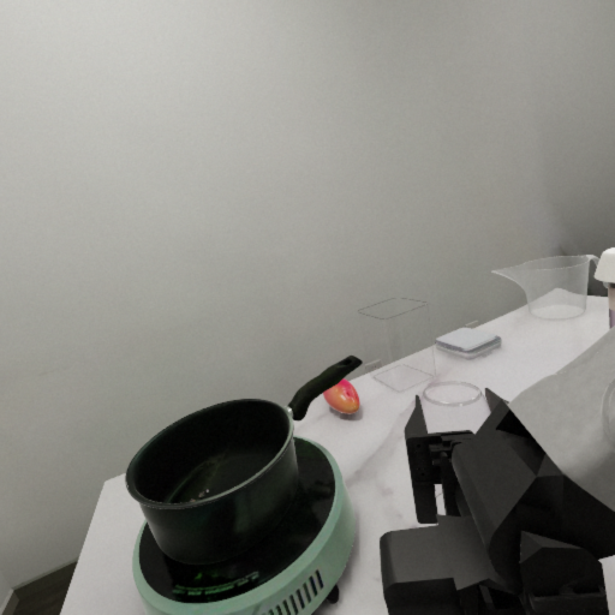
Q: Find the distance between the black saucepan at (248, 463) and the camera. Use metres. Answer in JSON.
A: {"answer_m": 0.49}
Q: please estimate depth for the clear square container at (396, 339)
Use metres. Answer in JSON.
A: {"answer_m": 0.67}
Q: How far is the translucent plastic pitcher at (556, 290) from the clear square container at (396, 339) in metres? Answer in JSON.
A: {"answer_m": 0.50}
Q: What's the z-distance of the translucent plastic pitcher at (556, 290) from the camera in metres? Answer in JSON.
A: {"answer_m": 0.84}
